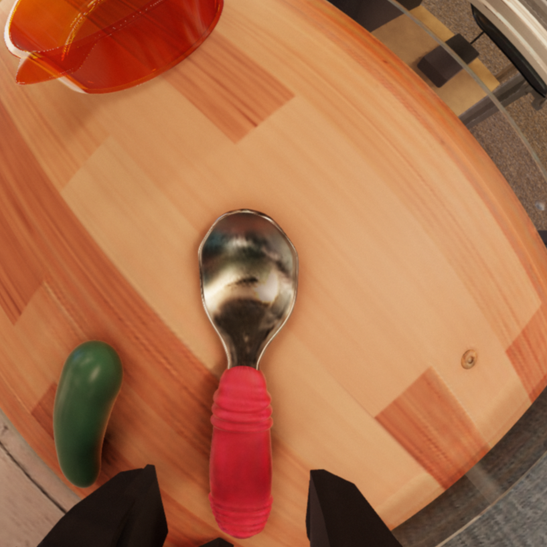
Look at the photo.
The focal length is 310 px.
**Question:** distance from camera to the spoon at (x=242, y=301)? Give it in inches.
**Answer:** 4.0 in.

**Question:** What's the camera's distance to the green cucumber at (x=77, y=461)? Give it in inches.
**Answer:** 3.4 in.

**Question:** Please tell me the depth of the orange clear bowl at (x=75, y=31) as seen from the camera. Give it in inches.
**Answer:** 3.8 in.

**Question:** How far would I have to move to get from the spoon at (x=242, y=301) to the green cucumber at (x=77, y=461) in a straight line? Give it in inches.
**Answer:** 3.5 in.

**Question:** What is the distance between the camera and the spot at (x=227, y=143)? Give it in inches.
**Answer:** 4.0 in.

